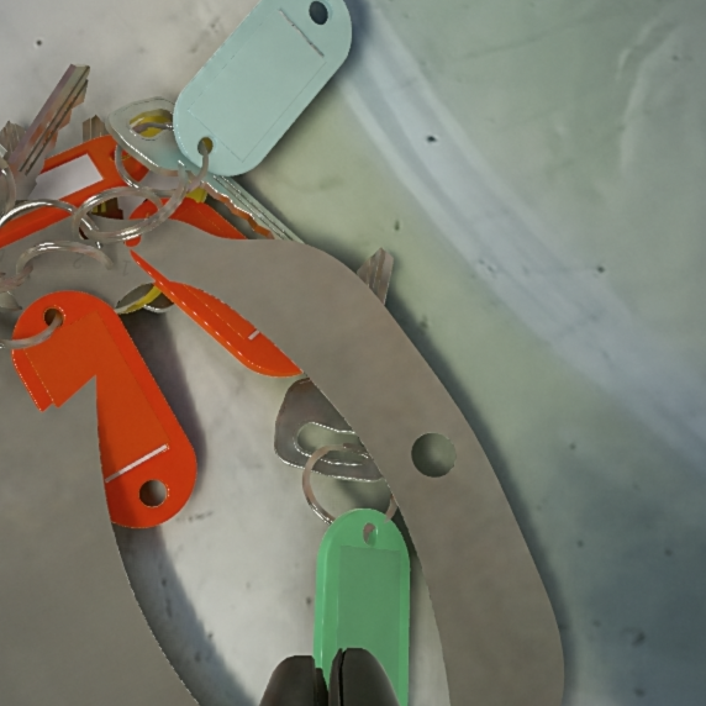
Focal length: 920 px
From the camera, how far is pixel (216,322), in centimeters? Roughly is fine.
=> 18 centimeters
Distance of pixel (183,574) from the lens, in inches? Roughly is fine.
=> 7 inches
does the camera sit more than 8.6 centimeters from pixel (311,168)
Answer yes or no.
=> Yes
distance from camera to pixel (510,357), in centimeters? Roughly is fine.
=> 19 centimeters
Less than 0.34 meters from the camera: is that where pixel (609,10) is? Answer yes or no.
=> Yes
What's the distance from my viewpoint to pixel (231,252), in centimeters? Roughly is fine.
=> 19 centimeters
